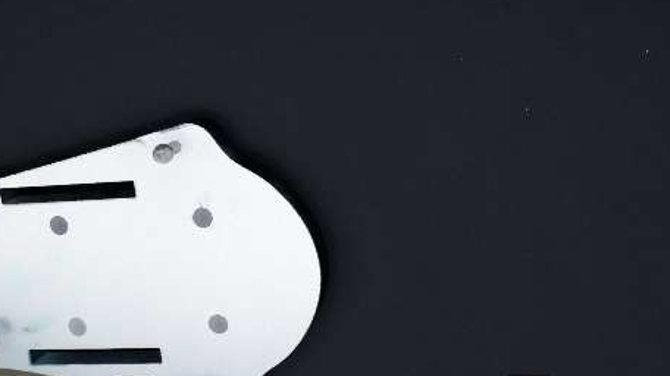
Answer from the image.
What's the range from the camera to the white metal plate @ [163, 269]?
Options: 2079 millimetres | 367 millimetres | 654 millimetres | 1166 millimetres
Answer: 654 millimetres
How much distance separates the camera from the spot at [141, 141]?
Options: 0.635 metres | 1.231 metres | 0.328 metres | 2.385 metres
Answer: 0.635 metres
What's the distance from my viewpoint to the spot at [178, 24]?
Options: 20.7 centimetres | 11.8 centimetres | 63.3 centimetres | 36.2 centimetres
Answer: 63.3 centimetres
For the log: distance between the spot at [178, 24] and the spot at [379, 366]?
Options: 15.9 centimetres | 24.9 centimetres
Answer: 24.9 centimetres
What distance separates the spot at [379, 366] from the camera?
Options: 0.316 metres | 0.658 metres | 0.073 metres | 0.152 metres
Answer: 0.658 metres
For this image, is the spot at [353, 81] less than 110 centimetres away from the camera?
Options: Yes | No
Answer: Yes
